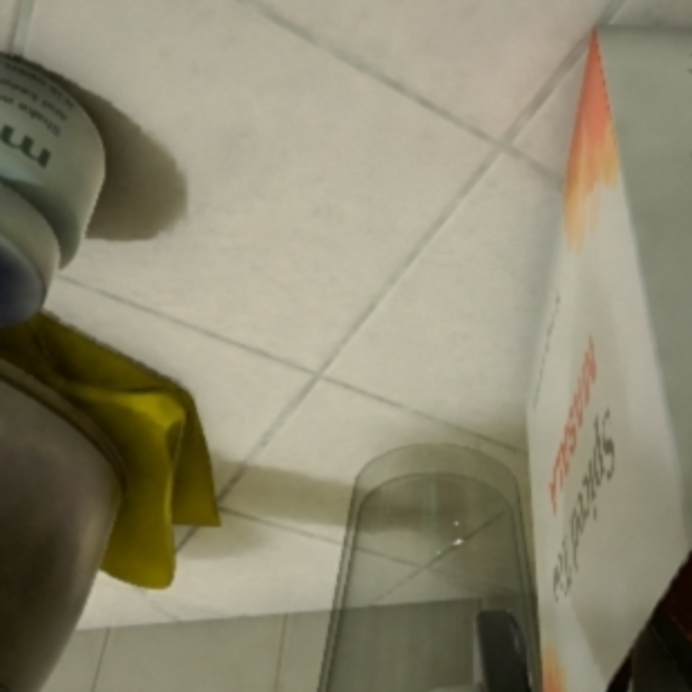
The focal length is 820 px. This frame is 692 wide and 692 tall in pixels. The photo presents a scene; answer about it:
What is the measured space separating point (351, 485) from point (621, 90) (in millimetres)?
214

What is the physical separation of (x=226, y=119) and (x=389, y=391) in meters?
0.114

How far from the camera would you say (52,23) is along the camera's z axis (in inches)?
7.72

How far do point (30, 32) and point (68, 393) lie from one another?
0.119m

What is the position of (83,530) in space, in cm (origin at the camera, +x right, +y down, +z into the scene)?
(-8.6, 6.1, 27.9)

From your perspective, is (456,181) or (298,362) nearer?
(456,181)

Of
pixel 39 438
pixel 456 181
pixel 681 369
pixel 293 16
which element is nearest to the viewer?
pixel 681 369

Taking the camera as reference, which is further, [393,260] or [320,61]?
[393,260]

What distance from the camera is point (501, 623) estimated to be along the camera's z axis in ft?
0.487

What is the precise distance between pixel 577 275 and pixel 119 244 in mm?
132

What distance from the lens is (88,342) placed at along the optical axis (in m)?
0.278

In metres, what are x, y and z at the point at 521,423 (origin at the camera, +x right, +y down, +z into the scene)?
(0.064, 0.028, 0.296)

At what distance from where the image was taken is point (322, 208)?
0.228 meters

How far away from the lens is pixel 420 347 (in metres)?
0.269

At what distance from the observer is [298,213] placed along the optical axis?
0.756 ft

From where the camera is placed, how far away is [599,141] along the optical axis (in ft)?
0.551

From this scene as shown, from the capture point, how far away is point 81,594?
11.26 inches

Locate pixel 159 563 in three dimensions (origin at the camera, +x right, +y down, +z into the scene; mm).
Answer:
(-77, 91, 346)

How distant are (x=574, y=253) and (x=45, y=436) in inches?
6.68

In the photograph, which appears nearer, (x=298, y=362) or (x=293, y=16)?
(x=293, y=16)

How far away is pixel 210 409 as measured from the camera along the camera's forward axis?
0.305 metres

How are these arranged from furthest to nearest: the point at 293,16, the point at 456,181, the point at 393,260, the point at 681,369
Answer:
1. the point at 393,260
2. the point at 456,181
3. the point at 293,16
4. the point at 681,369

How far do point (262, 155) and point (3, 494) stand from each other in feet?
0.404
